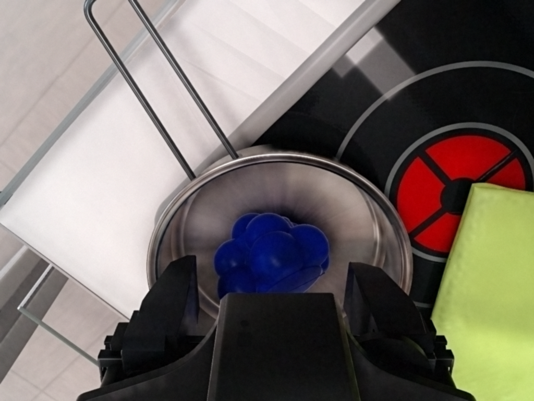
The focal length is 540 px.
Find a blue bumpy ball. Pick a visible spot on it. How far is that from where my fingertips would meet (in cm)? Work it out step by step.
Where the fingertips would meet: at (274, 281), depth: about 19.7 cm
Blue bumpy ball: at (254, 246), depth: about 19.0 cm
Ahead = object depth - fingertip depth = 19.0 - 19.7 = -0.7 cm
Right of the fingertips: about -0.7 cm
Down from the fingertips: about -1.3 cm
Straight-line distance = sqrt(ahead^2 + right^2 + down^2) = sqrt((-0.7)^2 + (-0.7)^2 + (-1.3)^2) = 1.6 cm
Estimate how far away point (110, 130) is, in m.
0.21
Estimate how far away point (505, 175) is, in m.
0.22
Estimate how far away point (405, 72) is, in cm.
20.2
